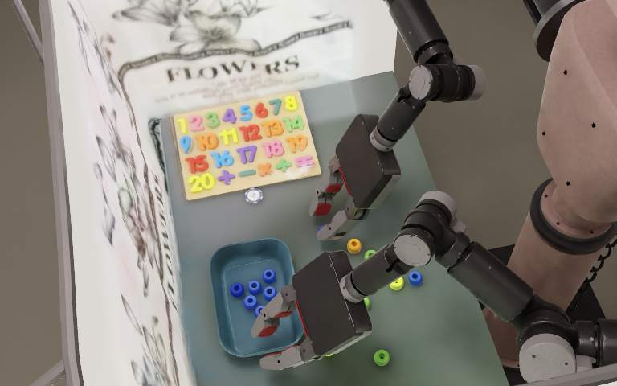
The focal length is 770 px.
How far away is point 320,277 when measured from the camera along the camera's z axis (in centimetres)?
125.0

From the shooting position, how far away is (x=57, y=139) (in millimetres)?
863

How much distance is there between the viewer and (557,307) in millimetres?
1141

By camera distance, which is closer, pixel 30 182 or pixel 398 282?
pixel 398 282

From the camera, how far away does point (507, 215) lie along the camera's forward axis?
2.453 meters

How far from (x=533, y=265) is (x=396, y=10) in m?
0.586

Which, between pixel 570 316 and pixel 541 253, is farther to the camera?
pixel 570 316

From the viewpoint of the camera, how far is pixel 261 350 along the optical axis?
1.466 m

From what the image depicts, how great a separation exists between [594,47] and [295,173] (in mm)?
725

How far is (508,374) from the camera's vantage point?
1.936 m

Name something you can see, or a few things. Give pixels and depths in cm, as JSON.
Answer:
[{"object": "number puzzle", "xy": [266, 149], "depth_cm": 170.0}]

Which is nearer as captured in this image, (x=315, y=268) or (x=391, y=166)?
(x=315, y=268)

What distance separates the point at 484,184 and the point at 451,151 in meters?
0.163

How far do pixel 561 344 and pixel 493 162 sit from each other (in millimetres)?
1580

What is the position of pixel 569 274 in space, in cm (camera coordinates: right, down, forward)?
(51.2, 16.0, 151.6)

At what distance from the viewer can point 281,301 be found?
133.3cm

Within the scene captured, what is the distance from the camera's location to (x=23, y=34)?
293.9 cm

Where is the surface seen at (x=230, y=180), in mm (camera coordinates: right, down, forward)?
(-169, -27, 1663)
